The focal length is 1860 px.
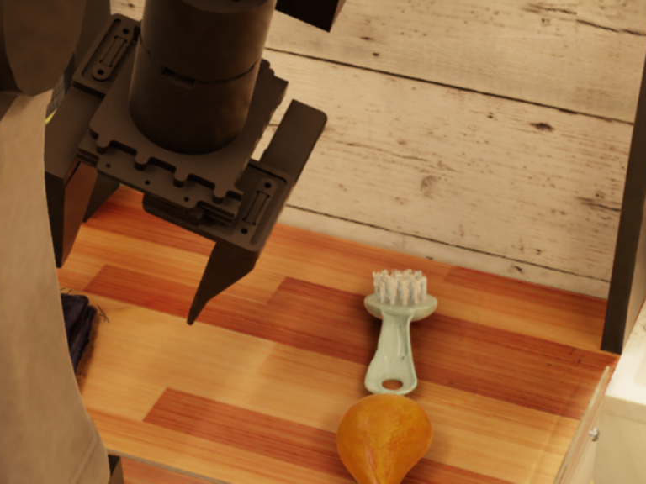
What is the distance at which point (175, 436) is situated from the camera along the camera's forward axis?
96.6cm

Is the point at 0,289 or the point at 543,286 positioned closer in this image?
the point at 0,289

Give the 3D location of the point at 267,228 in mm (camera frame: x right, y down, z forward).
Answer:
(-26, -7, 882)

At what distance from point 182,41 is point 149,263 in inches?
11.78

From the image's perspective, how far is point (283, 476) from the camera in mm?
942

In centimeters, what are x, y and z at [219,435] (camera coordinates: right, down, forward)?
(-5.4, 10.1, 96.7)

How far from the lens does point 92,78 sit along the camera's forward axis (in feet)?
2.998

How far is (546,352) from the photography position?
1.025m

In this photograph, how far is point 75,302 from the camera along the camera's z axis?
103.4cm

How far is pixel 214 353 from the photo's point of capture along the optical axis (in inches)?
40.25

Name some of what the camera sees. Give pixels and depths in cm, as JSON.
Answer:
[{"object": "drumstick", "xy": [385, 421], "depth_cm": 92.9}, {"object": "scrub brush", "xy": [395, 311], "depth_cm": 102.2}]

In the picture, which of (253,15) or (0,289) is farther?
(253,15)

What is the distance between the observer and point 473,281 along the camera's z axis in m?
1.078

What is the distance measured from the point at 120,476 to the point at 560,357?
380 mm

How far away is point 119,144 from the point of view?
0.873 m

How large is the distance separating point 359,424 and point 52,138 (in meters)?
0.208

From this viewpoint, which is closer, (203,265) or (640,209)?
(640,209)

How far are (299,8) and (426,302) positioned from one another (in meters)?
0.200
